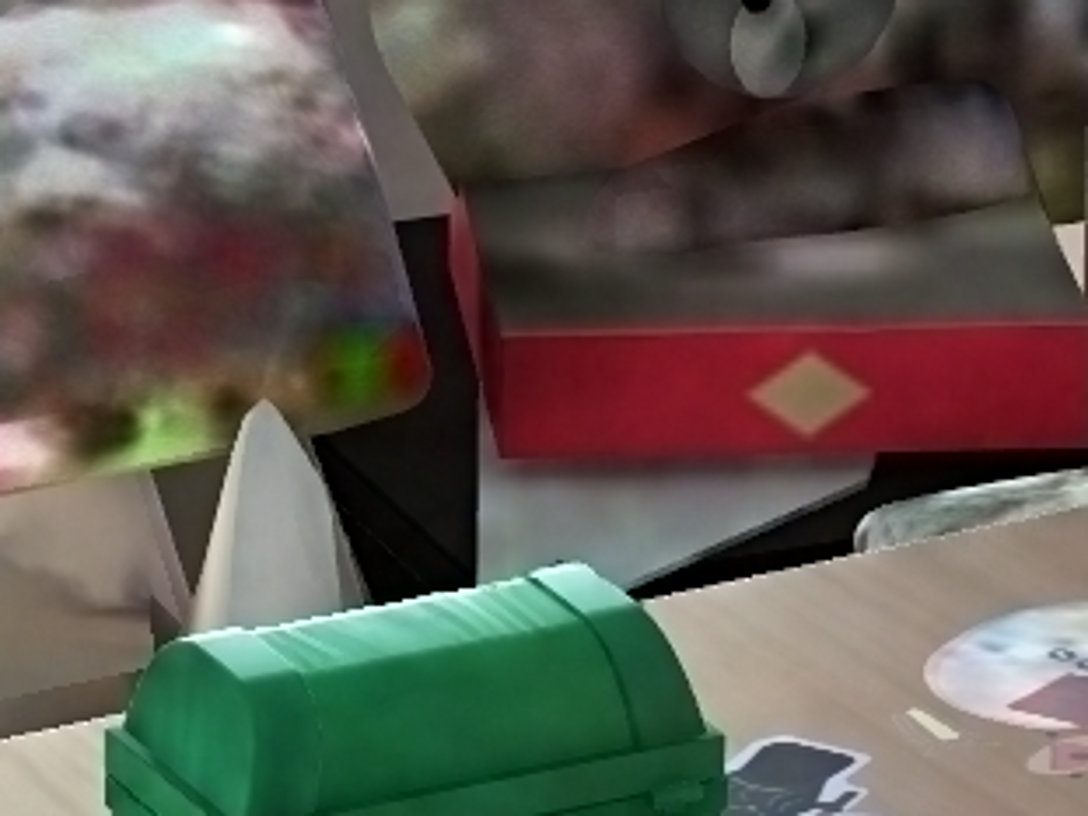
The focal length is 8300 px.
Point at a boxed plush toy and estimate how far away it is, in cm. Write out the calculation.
Pixel: (921, 134)
Endpoints: (807, 98), (816, 233)
Apparent span = √((816 - 807)² + (233 - 98)²) = 135 px
True span ≈ 5.9 cm
Depth = focal length × true span / apparent span = 8300 × 5.9 / 135 = 362.7 cm
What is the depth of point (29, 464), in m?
3.236
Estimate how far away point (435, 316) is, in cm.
366.8
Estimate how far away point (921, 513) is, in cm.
326.5
